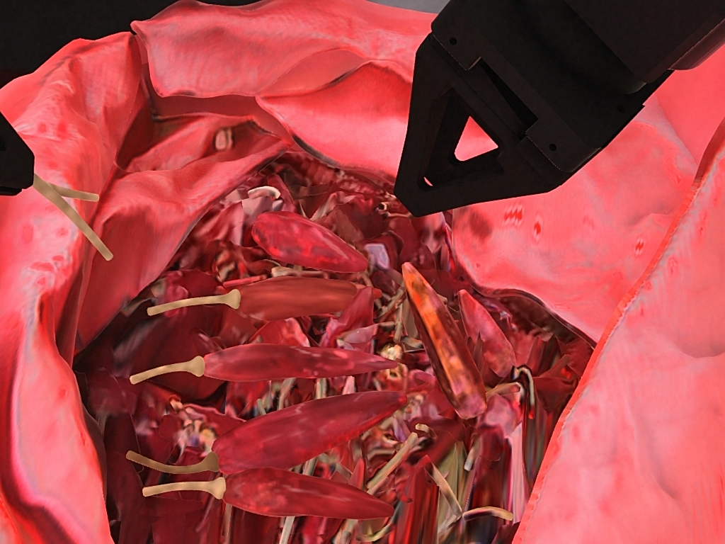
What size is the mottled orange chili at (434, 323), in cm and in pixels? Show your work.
True span ~ 9.1 cm
Endpoints: (406, 262), (476, 416)
Apparent span = sqrt((476 - 406)**2 + (416 - 262)**2) = 169 px
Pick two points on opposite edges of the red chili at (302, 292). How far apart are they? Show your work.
True span ~ 2.1 cm
Endpoints: (300, 277), (305, 315)
Apparent span = sqrt((305 - 300)**2 + (315 - 277)**2) = 38 px
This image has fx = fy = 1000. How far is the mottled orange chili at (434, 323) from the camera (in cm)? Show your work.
Distance from the camera = focal length * true span / apparent span = 1000 * 9.1 / 169 = 53.8 cm
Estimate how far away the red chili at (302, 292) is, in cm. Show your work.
Distance from the camera = focal length * true span / apparent span = 1000 * 2.1 / 38 = 55.3 cm
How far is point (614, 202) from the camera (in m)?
0.551
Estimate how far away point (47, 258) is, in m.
0.443
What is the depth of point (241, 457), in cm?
48.9
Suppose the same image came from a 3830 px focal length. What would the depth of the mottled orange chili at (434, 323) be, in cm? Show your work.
Distance from the camera = focal length * true span / apparent span = 3830 * 9.1 / 169 = 206.2 cm
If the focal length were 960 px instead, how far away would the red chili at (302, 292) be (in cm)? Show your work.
Distance from the camera = focal length * true span / apparent span = 960 * 2.1 / 38 = 53.1 cm
